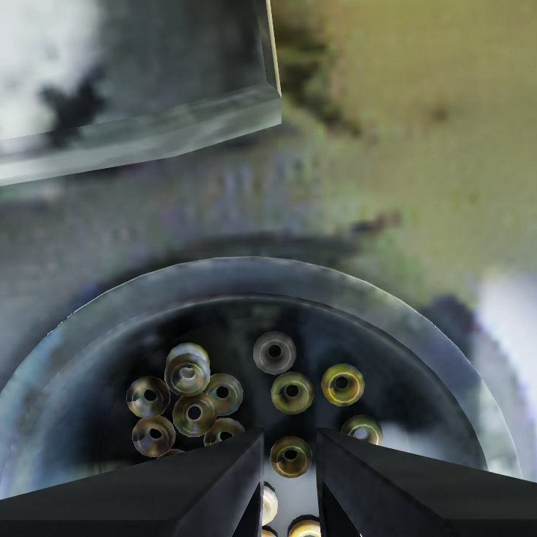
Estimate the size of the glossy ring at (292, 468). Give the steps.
Physical size ≈ 1.1 cm
Opposite edges: (270, 457), (312, 457)
Size in pixels = 312 − 270 = 42 px
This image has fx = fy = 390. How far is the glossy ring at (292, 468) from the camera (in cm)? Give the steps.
Distance = focal length × physical size ÷ size in pixels = 390 × 1.1 ÷ 42 = 10.2 cm
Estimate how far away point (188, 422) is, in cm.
9.8
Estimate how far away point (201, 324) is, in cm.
10.2
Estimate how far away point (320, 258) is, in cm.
7.9
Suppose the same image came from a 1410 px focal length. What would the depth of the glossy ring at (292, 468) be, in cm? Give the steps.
Distance = focal length × physical size ÷ size in pixels = 1410 × 1.1 ÷ 42 = 36.9 cm
